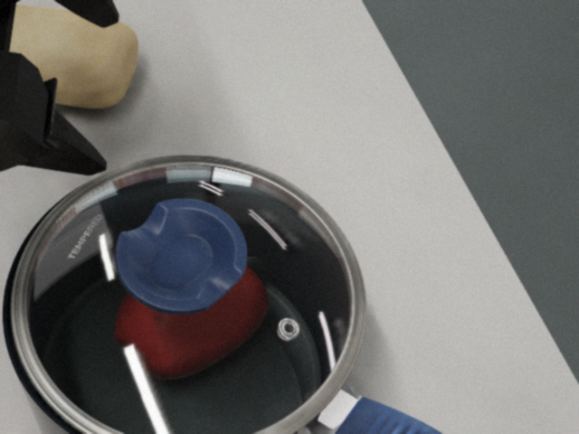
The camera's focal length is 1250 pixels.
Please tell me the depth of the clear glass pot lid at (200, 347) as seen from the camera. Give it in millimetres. 575 mm.
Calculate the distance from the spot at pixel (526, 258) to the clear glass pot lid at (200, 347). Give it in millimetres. 1119 mm.
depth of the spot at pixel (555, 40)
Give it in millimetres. 1857 mm.
